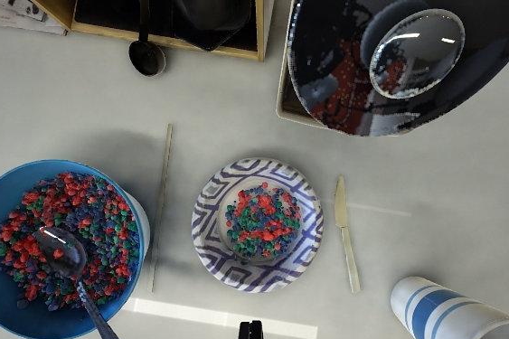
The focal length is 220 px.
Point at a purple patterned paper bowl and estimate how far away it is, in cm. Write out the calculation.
Pixel: (219, 189)
Opposite edges: (257, 157), (257, 292)
Size in pixels = 292 - 157 = 135 px
True size ≈ 14.8 cm
Depth = focal length × true size / size in pixels = 220 × 14.8 / 135 = 24.1 cm
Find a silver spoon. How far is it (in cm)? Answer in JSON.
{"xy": [71, 268], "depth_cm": 24.3}
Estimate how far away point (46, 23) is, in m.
0.277
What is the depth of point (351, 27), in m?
0.118
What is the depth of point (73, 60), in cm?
28.1
